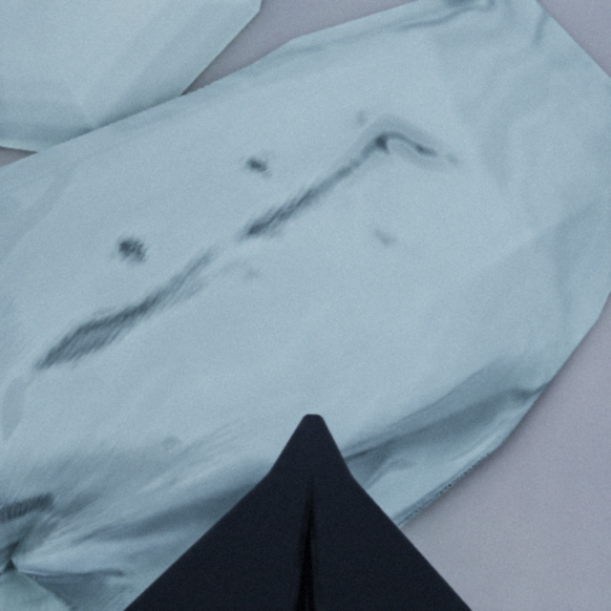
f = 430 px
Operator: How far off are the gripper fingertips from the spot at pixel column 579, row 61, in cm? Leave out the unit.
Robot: 36.3
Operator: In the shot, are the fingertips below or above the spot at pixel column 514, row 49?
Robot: Below.
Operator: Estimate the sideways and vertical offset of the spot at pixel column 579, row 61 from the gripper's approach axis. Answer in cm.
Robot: right: 19.2; up: 10.5
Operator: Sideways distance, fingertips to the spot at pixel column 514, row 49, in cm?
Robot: right: 13.6
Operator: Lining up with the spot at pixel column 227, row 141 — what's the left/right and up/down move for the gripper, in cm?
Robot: left: 5.6; up: 5.6
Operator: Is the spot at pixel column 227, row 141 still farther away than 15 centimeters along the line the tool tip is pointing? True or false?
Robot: True.
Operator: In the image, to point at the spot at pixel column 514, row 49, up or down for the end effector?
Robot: up
